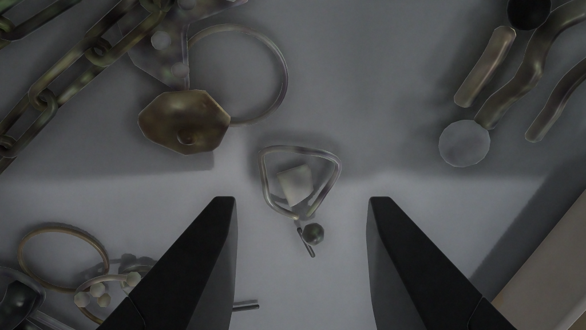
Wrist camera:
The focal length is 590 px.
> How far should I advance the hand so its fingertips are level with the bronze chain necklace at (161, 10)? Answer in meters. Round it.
Approx. 0.01 meters
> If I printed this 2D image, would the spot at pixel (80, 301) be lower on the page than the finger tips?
Yes
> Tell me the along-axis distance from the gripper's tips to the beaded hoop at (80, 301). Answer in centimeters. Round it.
Approx. 1 centimeter
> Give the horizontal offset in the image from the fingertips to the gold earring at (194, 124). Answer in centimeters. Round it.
2 centimeters to the left
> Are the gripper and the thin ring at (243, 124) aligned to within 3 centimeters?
Yes
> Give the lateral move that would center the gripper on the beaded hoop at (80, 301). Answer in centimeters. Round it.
6 centimeters to the left
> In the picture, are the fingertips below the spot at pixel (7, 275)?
No
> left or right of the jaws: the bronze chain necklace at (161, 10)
Left
